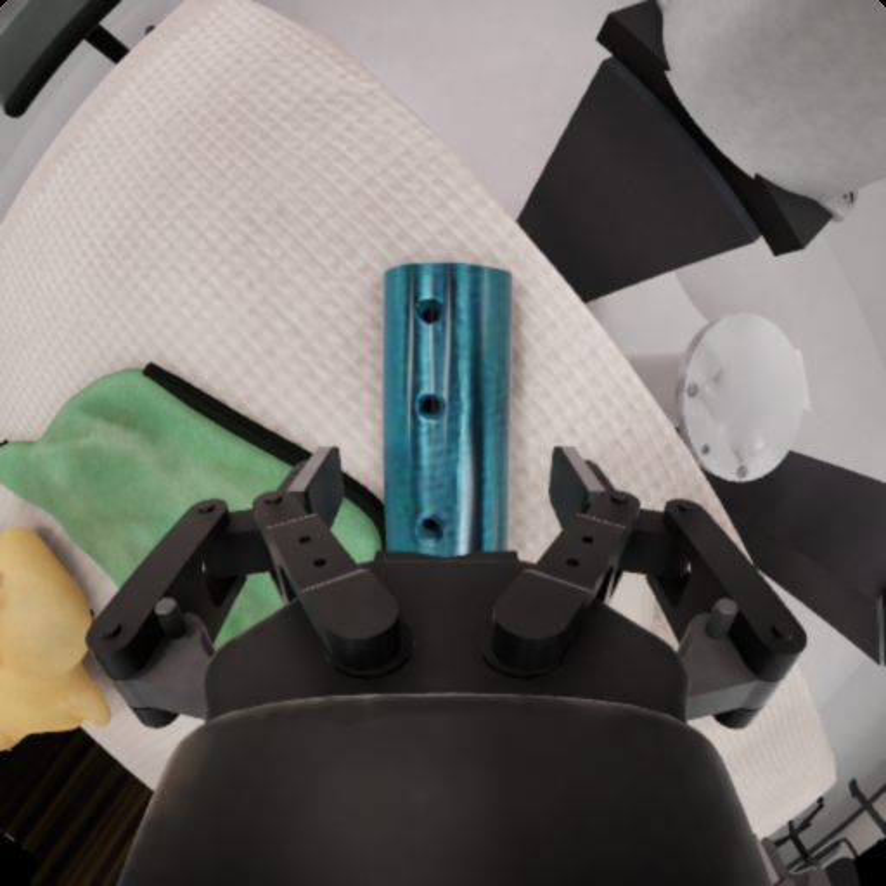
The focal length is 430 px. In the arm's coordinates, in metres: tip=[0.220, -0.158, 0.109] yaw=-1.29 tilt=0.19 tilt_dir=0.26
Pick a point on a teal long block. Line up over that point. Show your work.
Teal long block: pixel (471, 435)
Where the gripper would land: (446, 454)
Gap right in the image ~ 0.010 m
Gap up in the image ~ 0.007 m
Image right, in the arm's axes = (cos(yaw), sin(yaw)) = (cos(-1.29), sin(-1.29)) = (0.277, -0.961)
Image up, in the arm's axes = (-sin(yaw), cos(yaw)) = (0.961, 0.277)
Move = gap right * image right + gap up * image up = 0.010 * (0.277, -0.961) + 0.007 * (0.961, 0.277) = (0.009, -0.008) m
Target = tip + move = (0.220, -0.158) + (0.009, -0.008) = (0.229, -0.166) m
Distance to move = sqrt(0.009**2 + (-0.008)**2) = 0.012 m
Lined up to begin with (within 0.02 m)? 0.012 < 0.02, so yes
